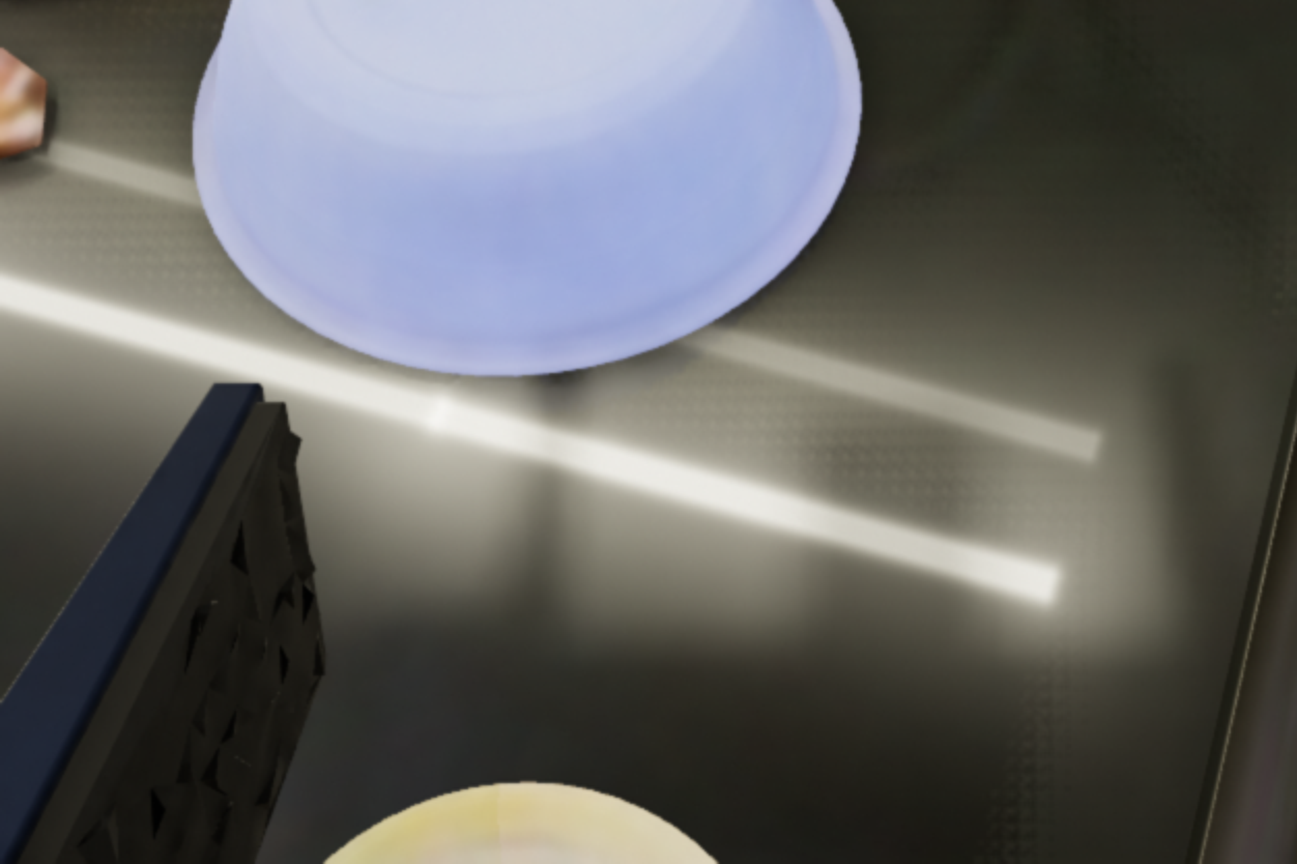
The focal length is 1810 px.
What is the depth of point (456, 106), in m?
0.277
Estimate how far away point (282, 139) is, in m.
0.287
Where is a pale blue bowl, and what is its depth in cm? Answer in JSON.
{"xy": [674, 102], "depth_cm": 28.1}
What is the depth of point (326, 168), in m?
0.283
